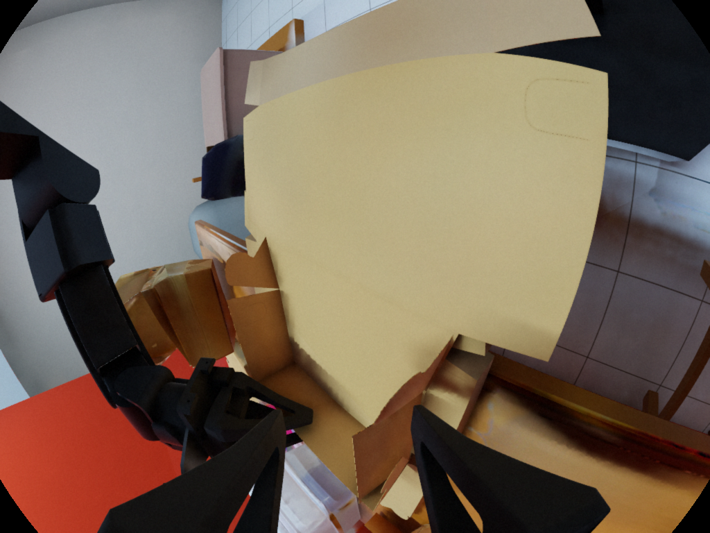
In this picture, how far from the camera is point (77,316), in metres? 0.197
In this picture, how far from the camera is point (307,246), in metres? 0.185
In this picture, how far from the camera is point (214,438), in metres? 0.186
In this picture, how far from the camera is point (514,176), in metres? 0.080
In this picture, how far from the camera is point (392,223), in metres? 0.125
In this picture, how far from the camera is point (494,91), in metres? 0.075
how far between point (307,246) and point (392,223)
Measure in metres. 0.077
